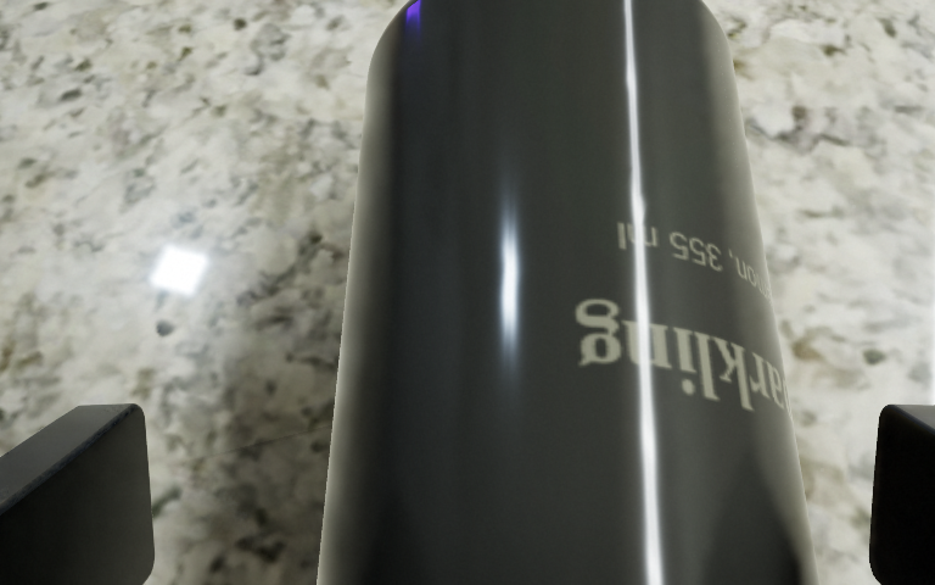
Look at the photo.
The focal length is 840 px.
For the fingertips to be even with the surface at (315, 81), the arm must advance 99 mm.
The horizontal and vertical correction to target the surface at (934, 40) is 108 mm to the right and 65 mm up.
I need to move sideways to line up with the surface at (244, 256), and the move is 52 mm to the left.
I need to move sideways to line up with the surface at (315, 81), and the move is 41 mm to the left.
